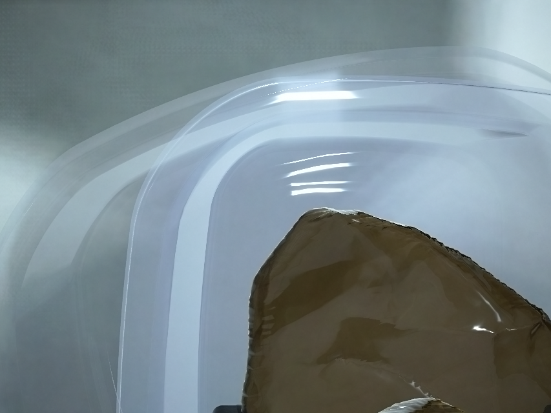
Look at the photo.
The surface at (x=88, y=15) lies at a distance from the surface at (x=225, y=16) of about 3.8 cm.
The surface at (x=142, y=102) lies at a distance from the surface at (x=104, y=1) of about 3.0 cm.
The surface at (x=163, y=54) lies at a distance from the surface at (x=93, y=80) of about 2.1 cm.
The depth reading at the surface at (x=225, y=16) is 21.0 cm.
